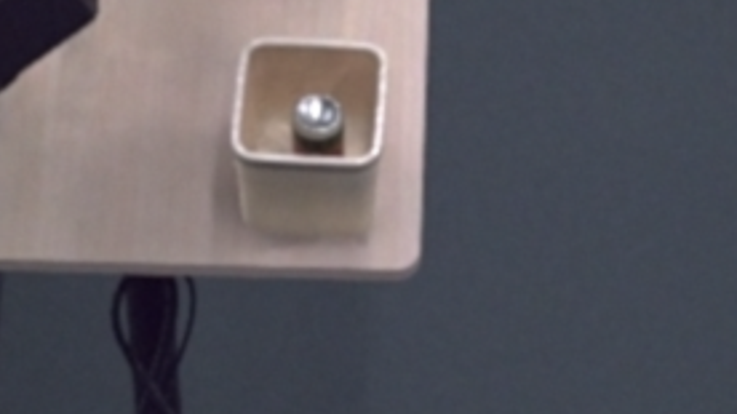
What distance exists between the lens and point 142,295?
4.703 metres

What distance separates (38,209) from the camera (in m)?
4.576

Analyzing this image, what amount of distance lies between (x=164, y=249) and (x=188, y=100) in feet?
0.654

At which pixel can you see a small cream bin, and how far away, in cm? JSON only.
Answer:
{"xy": [332, 68], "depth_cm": 454.5}

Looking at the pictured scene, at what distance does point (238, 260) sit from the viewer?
453.8 cm

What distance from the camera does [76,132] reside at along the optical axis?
4.634 meters

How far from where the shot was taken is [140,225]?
456.4cm

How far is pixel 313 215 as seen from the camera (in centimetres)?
452.0

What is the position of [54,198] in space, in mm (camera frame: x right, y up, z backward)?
(-340, 9, -4584)

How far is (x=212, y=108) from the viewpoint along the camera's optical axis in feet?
15.262

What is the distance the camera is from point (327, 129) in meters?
4.450

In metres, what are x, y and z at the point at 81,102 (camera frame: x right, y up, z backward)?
(-0.316, 0.115, -4.656)
